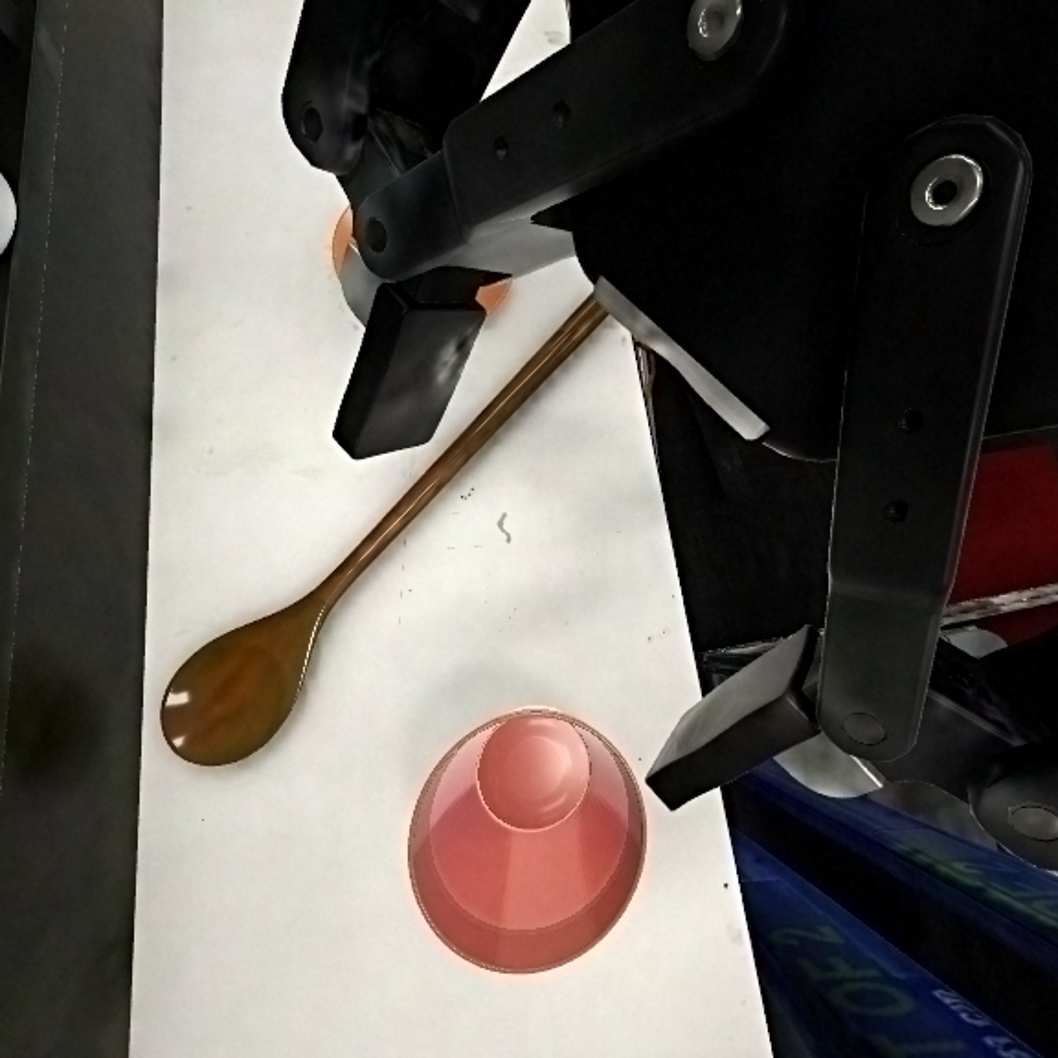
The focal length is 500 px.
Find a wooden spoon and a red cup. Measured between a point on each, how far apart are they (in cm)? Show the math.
Wooden spoon: pixel (261, 686), depth ≈ 22.9 cm
Red cup: pixel (555, 847), depth ≈ 21.6 cm
Difference across the image ≈ 15.0 cm
Depth difference = 22.9 - 21.6 = 1.3 cm
Straight-line distance = √(difference across the image² + depth difference²) = √(15.0² + 1.3²) = 15.1 cm
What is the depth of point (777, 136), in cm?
5.0
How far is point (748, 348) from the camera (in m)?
0.058
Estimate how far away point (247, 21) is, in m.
0.308
